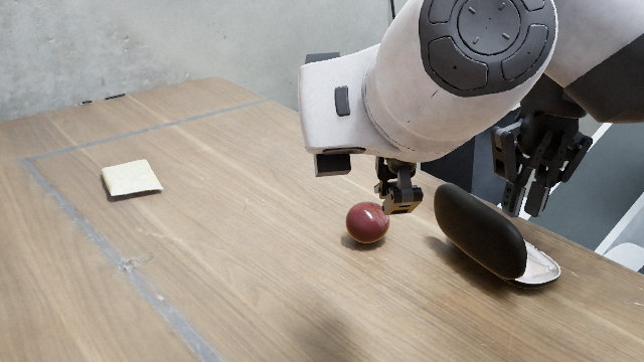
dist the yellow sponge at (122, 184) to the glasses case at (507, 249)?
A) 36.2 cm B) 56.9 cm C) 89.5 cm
B) 56.9 cm
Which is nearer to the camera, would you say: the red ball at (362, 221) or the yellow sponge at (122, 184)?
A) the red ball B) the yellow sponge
A) the red ball
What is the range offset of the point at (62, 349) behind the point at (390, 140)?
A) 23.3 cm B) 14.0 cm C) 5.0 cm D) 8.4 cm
A) 23.3 cm
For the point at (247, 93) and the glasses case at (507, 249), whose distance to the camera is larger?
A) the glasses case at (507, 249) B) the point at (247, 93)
B) the point at (247, 93)
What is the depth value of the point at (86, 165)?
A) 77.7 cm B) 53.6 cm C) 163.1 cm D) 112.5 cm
D) 112.5 cm
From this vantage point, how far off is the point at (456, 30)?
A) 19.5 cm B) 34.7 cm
B) 34.7 cm
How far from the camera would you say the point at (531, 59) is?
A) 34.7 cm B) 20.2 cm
A) 34.7 cm
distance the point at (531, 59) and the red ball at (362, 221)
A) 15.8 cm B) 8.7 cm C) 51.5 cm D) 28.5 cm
C) 51.5 cm
